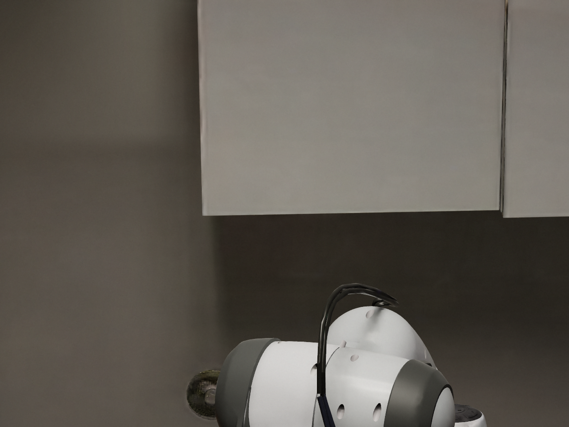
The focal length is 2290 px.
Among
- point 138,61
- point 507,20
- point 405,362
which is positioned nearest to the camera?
point 405,362

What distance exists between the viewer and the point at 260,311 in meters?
3.297

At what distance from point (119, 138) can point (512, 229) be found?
57.2 centimetres

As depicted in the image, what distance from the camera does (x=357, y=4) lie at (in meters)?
2.813

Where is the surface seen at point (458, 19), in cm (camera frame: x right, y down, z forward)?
(21.4, -23.9, 282.3)

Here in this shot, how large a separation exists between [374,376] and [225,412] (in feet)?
0.464

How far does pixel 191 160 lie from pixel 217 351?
295 millimetres

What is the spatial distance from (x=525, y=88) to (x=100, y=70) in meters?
0.634

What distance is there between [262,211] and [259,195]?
0.070ft

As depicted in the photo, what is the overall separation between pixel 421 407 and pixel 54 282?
53.79 inches

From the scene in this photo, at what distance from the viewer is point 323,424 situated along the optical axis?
200.5cm

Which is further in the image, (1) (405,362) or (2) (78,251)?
(2) (78,251)

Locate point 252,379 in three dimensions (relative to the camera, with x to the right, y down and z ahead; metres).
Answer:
(-0.029, 0.147, 2.034)

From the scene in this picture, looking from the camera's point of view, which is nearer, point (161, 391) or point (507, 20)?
point (507, 20)

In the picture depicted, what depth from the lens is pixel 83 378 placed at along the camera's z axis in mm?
3330

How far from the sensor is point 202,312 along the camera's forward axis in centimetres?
329.6

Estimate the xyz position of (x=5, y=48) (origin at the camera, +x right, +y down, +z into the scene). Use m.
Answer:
(-0.383, -0.227, 3.148)

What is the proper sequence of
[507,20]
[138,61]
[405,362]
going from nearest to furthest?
1. [405,362]
2. [507,20]
3. [138,61]

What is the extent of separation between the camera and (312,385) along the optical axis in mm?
2012

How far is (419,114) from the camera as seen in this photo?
9.408 feet

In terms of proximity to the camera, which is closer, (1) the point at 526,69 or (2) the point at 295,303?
(1) the point at 526,69

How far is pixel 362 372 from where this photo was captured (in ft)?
6.596

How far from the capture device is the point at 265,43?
282.9 cm
